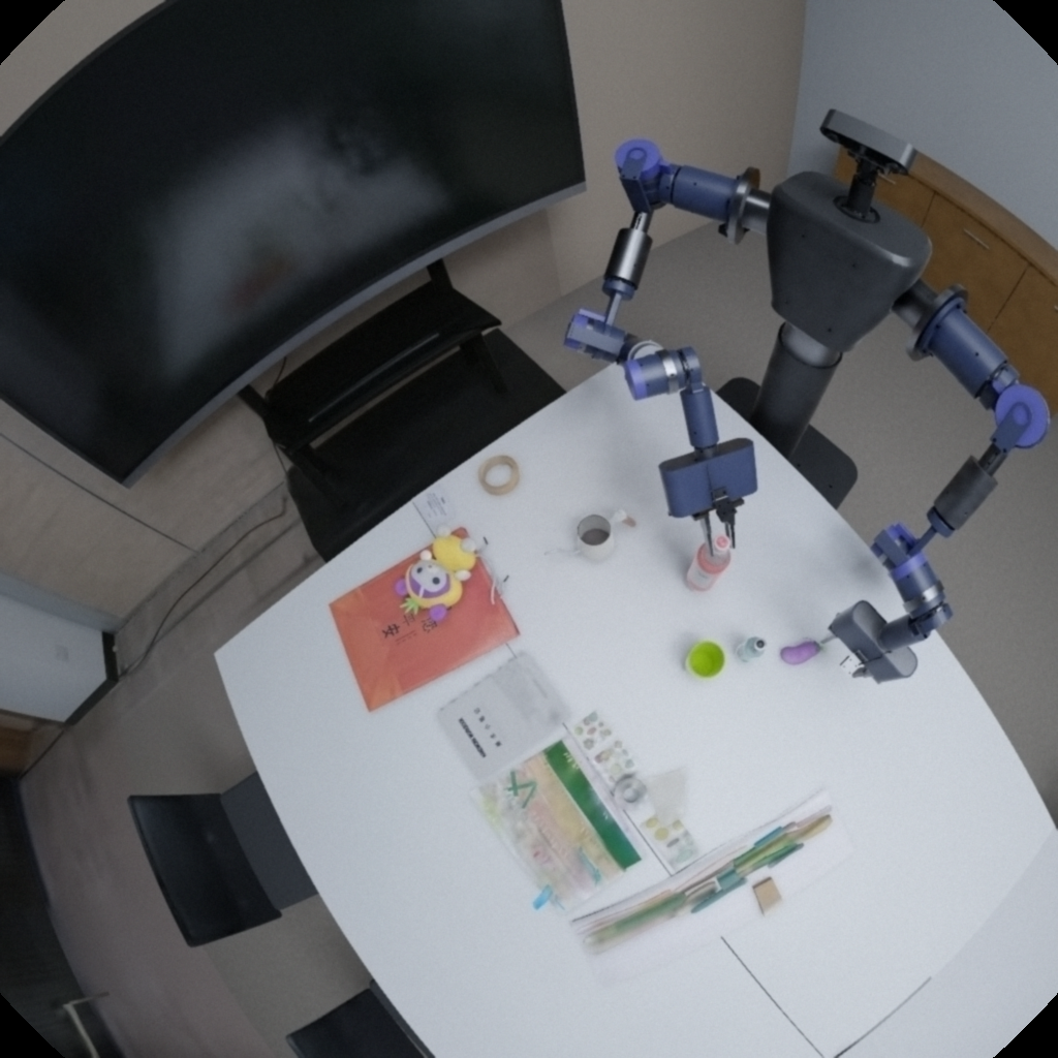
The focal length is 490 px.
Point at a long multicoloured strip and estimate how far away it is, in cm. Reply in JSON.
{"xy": [650, 941], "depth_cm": 71.6}
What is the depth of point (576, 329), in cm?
90.1
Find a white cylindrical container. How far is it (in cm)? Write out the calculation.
Position in the image: (594, 533)
Opposite edges: (578, 525), (607, 556)
Apparent size = √((607 - 578)² + (556 - 525)²) = 42 px
Physical size ≈ 9.4 cm
Distance from the camera = focal length · physical size / apparent size = 490 · 9.4 / 42 = 109.7 cm
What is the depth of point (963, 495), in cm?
62.1
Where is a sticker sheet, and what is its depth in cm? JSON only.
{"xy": [676, 841], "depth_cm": 80.0}
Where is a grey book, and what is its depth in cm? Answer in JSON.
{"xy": [481, 723], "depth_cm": 95.2}
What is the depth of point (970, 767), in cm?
69.2
